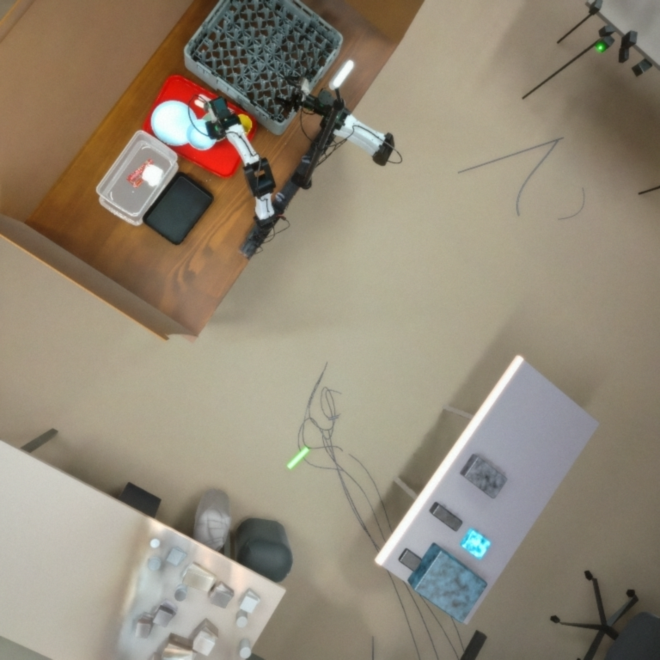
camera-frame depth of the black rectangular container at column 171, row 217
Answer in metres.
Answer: 2.18 m
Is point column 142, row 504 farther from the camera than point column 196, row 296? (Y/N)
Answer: Y
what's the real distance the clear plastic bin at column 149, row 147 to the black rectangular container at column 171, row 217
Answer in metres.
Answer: 0.30 m
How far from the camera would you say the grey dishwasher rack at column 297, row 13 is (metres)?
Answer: 2.23 m
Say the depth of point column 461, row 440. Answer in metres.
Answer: 2.48 m
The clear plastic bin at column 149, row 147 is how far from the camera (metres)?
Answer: 2.15 m
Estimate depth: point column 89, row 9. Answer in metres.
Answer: 1.60 m
